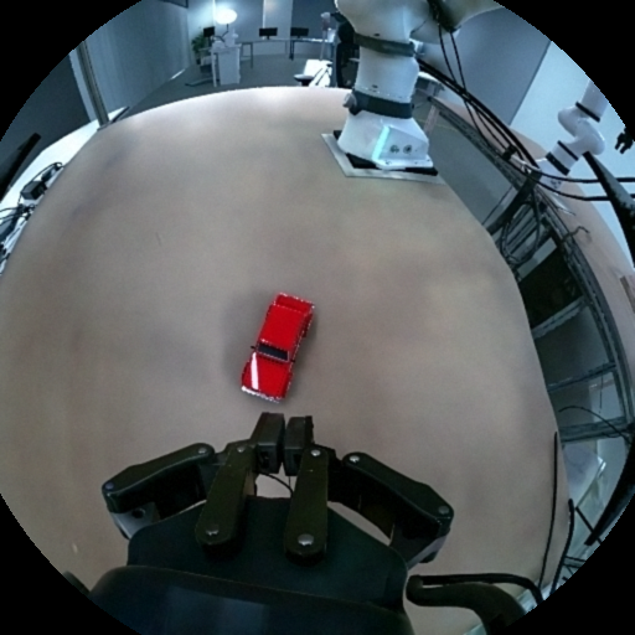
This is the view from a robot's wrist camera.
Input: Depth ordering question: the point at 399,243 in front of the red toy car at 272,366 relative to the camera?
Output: No.
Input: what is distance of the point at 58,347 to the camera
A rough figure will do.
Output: About 9 in.
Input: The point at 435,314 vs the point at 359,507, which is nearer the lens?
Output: The point at 359,507.
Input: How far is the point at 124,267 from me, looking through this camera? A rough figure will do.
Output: About 12 in.
